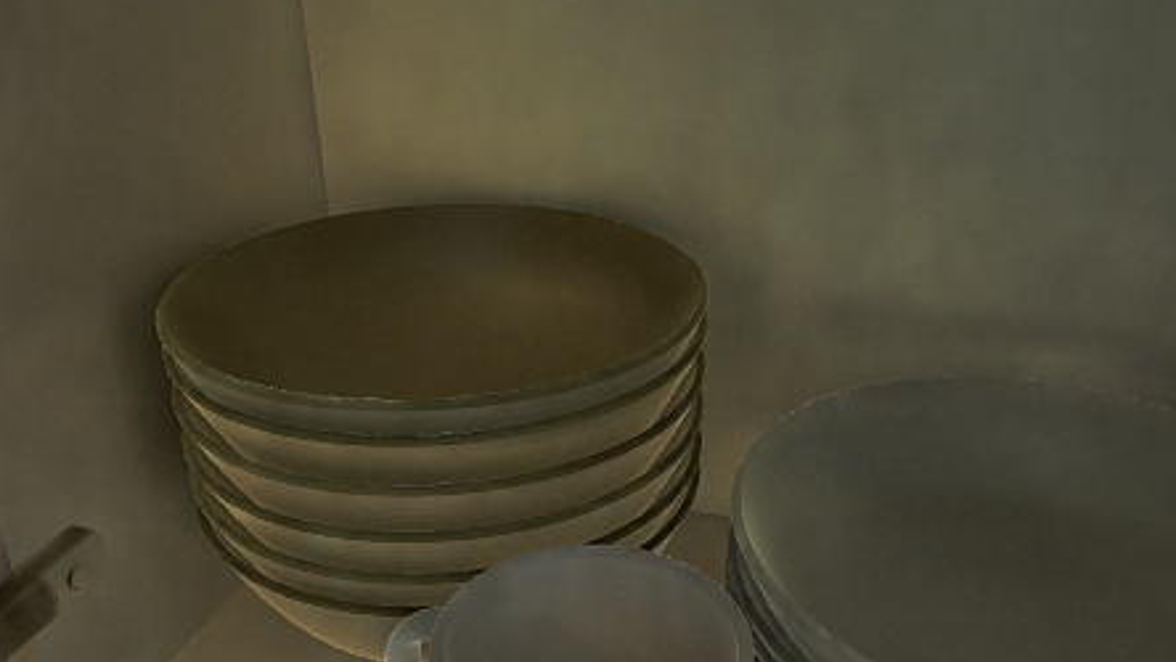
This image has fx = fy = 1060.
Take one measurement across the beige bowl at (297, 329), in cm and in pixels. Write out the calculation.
True size ≈ 18.7 cm
Edges: (156, 319), (701, 319)
Size in the image = 701 - 156 = 545 px
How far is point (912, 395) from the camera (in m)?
0.402
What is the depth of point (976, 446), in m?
0.404
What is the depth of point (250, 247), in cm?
41.5
